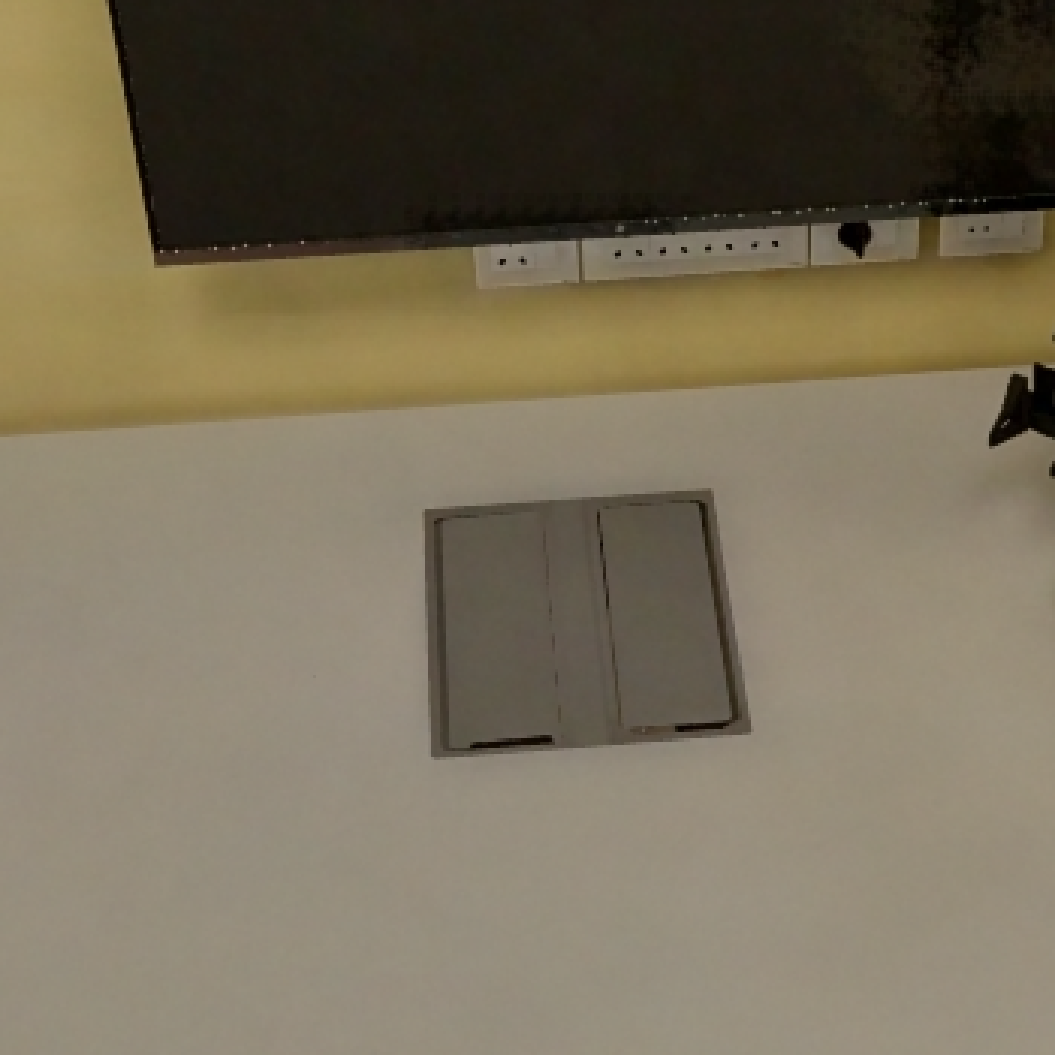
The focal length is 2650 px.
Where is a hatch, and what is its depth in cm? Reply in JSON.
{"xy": [652, 655], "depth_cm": 267.7}
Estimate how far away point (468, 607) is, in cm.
274.2
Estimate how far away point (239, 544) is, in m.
2.829
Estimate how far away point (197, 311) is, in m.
2.897
